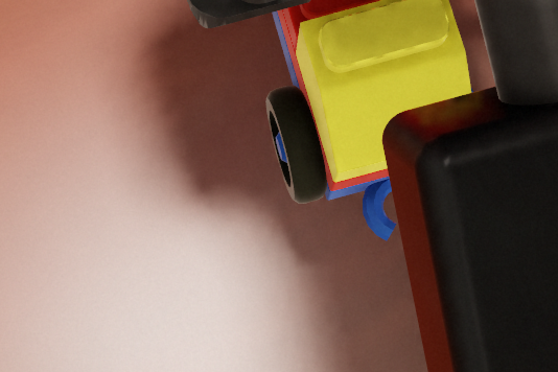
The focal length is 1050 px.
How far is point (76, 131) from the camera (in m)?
0.357
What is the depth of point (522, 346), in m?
0.130
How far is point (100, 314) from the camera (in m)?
0.347
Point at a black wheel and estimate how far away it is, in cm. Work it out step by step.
Position in the image: (305, 164)
Edges: (282, 86), (311, 201)
Size in pixels = √((311 - 282)² + (201 - 86)²) = 119 px
Real size ≈ 2.8 cm
Depth = focal length × real size / size in pixels = 1050 × 2.8 / 119 = 24.7 cm
